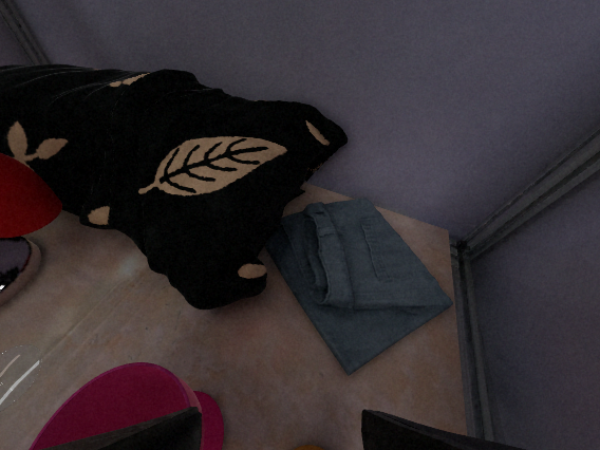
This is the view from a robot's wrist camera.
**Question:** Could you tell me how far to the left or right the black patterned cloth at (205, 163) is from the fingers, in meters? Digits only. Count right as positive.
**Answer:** -0.099

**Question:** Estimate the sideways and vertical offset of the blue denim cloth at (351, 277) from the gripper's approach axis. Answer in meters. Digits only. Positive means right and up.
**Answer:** (0.110, -0.072)

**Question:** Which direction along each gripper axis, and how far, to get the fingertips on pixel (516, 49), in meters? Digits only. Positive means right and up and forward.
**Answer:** (0.285, 0.237, 0.227)

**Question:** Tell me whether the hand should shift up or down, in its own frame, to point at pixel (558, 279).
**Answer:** down

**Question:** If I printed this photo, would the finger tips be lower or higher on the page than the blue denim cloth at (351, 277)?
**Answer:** lower

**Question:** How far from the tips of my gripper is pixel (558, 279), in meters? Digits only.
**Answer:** 0.434

